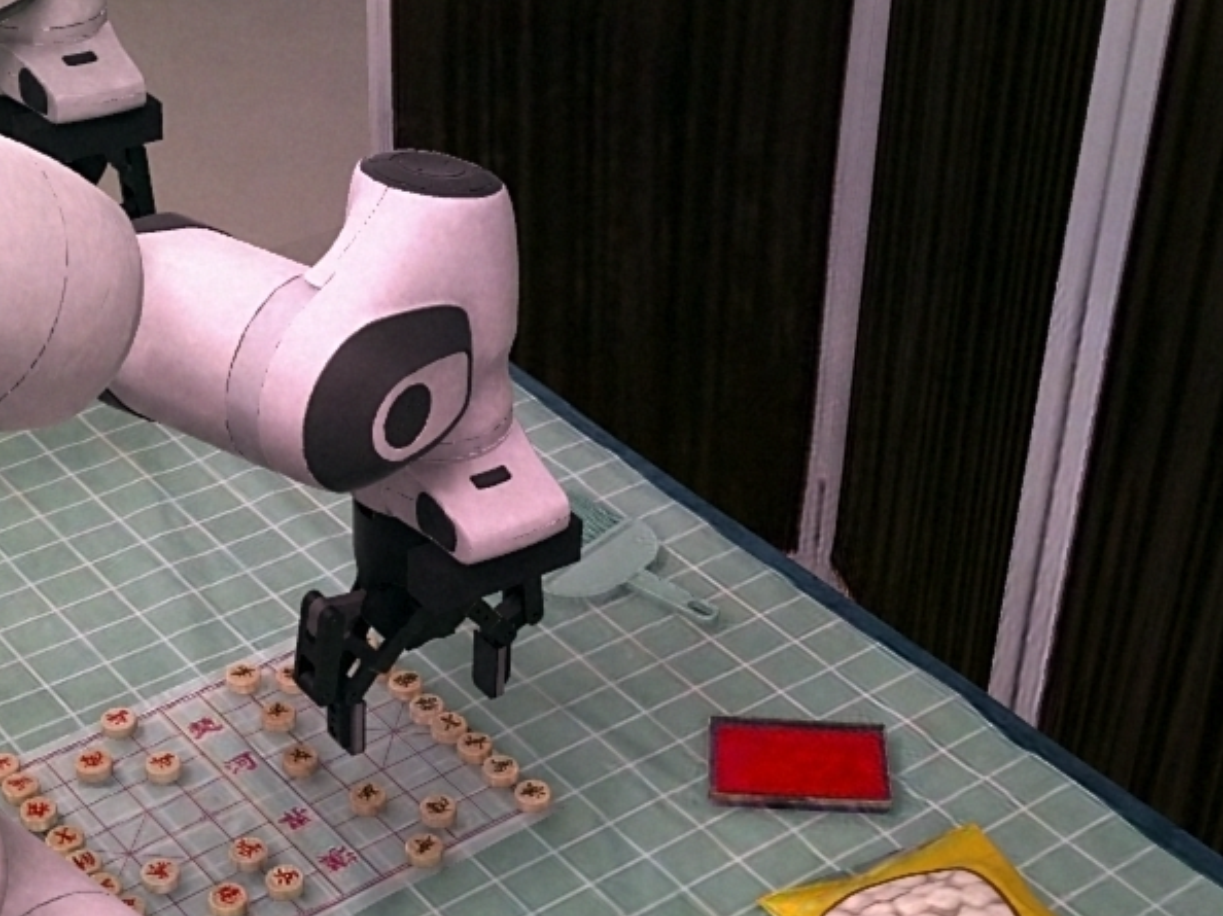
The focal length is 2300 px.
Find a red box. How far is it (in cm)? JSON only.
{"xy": [824, 783], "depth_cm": 158.8}
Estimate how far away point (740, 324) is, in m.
2.480
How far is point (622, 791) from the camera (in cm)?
159.1
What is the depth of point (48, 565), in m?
1.785
